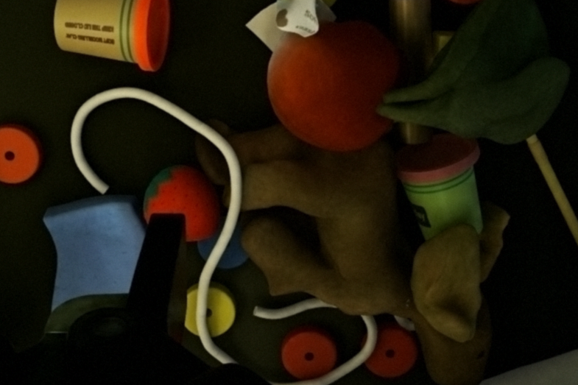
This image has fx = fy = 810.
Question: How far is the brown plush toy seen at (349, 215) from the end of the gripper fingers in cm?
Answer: The gap is 29.0 centimeters.

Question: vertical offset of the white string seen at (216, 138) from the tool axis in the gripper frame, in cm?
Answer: Move 8.4 centimeters down.

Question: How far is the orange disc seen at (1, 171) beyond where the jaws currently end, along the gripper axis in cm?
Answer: Around 31.6 centimeters to go.

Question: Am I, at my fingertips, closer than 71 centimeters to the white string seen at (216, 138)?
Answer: Yes

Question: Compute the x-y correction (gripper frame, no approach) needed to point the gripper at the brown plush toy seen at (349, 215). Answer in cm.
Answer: The gripper should go 2.7 centimeters to the right and 12.0 centimeters down.

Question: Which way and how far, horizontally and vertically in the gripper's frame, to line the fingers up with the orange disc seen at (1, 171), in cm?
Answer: The sideways and vertical offset from the gripper's axis to the orange disc seen at (1, 171) is 18.7 centimeters to the left and 11.4 centimeters down.

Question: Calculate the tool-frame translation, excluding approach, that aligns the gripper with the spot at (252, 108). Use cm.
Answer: To line the gripper up with the spot at (252, 108) in its own frame, it should move 2.9 centimeters to the left and 7.7 centimeters down.

